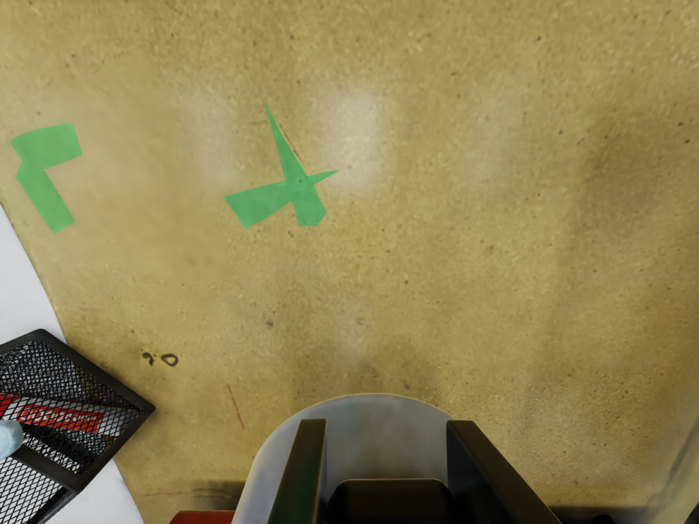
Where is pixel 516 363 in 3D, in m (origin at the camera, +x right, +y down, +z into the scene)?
(0.135, 0.082, 0.182)

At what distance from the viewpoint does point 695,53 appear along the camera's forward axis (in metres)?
0.124

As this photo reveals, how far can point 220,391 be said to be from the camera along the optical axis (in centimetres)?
19.6

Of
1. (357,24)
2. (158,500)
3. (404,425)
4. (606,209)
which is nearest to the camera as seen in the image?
(404,425)

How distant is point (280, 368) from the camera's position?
188 mm

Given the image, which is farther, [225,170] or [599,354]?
[599,354]

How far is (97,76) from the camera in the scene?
0.132m

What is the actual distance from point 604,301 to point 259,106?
0.894 feet

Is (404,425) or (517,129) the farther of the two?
(517,129)

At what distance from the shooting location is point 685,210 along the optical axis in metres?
0.147

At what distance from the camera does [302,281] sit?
166 millimetres

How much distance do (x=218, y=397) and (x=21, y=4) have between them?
0.911 feet

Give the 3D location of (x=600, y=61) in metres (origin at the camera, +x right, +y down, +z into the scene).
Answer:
(0.140, -0.112, 0.126)

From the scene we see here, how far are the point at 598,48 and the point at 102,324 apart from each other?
0.377 meters

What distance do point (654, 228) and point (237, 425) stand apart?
1.167 ft

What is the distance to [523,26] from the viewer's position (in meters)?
0.122

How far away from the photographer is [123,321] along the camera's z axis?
0.178 meters

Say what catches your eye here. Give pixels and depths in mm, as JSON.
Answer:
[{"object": "black mesh basket", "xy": [72, 487], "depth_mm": 143}]
